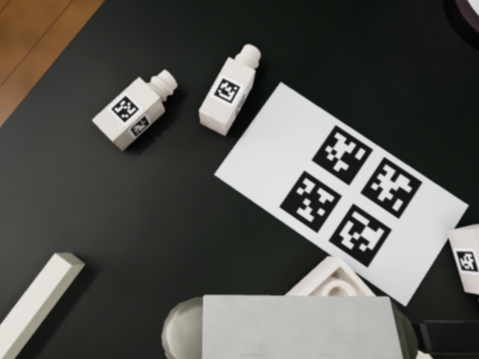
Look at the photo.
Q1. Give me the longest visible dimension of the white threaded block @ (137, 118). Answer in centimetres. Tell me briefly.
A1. around 9 cm

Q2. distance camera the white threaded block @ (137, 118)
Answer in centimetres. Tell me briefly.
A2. I'd say 29 cm.

